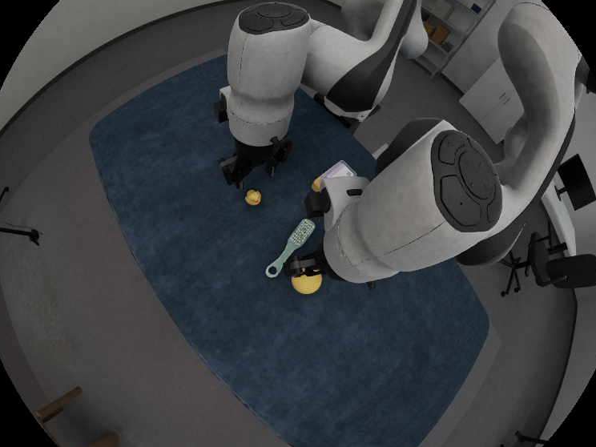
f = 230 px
Which of these is closer to the viewer: the spot at pixel (202, 125) or the spot at pixel (399, 173)? the spot at pixel (399, 173)
Looking at this photo, is the spot at pixel (194, 326) or the spot at pixel (202, 177) farther from where the picture was taken? the spot at pixel (202, 177)
i need the depth for the spot at pixel (287, 104)
In cm, please. 24.9 centimeters
depth of the spot at pixel (247, 412)
In cm, please. 92.3 centimeters
